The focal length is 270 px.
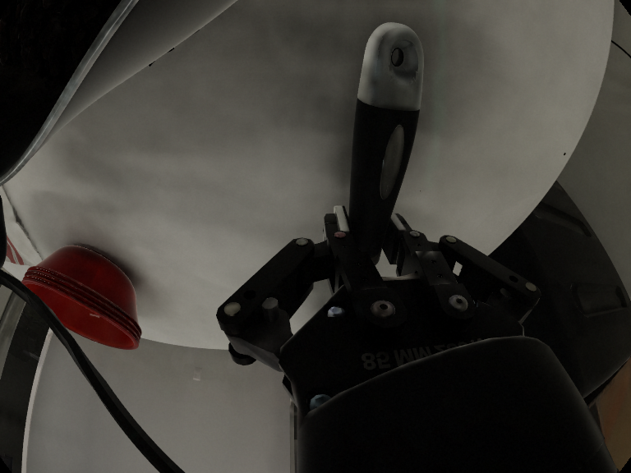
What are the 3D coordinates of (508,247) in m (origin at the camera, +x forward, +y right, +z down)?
(0.327, 0.293, 0.017)

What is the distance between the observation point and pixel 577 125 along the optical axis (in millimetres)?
125

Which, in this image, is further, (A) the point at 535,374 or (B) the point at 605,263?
(B) the point at 605,263

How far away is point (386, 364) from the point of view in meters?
0.065

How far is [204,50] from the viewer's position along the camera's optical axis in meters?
0.106

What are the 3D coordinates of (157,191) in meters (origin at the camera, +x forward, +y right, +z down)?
(0.173, -0.119, -0.034)

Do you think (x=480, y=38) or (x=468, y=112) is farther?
(x=468, y=112)

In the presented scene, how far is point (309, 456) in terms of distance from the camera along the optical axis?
0.040m

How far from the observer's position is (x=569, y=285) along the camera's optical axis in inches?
10.44

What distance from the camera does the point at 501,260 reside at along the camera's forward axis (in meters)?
0.340

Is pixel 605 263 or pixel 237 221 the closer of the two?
pixel 237 221

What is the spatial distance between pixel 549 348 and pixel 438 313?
0.038 meters

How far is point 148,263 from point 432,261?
26.3cm

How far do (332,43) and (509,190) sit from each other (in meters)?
0.181

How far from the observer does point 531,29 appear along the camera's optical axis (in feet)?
0.277

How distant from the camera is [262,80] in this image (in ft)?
0.402

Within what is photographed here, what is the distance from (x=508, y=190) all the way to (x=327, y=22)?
188 millimetres
